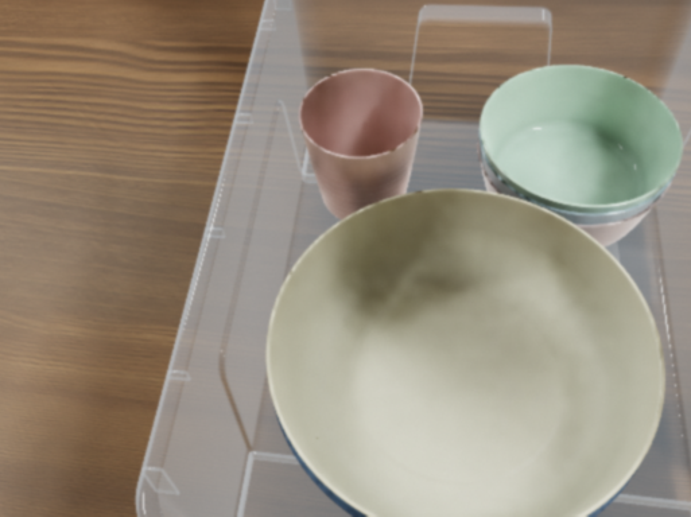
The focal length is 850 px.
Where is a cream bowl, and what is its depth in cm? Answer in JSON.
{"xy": [489, 372], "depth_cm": 47.7}
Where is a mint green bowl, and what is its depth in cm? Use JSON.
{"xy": [585, 116], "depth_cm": 57.5}
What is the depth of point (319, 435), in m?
0.459
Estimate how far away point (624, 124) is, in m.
0.560
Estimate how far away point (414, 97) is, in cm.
53.1
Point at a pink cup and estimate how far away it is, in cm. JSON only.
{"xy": [363, 109], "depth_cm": 56.9}
